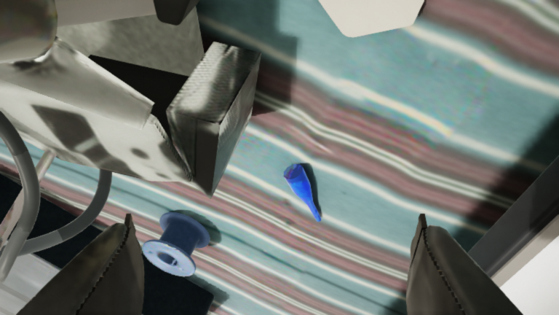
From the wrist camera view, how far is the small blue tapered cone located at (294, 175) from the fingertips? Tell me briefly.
It's 11.4 centimeters.

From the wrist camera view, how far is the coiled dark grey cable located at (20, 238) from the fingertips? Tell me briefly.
It's 10.7 centimeters.

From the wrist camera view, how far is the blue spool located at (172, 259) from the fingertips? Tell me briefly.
It's 19.3 centimeters.

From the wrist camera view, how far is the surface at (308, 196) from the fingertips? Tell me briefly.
It's 12.2 centimeters.

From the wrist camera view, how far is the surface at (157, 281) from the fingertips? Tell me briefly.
It's 24.2 centimeters.

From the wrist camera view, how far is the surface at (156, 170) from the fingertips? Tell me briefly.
It's 8.3 centimeters.

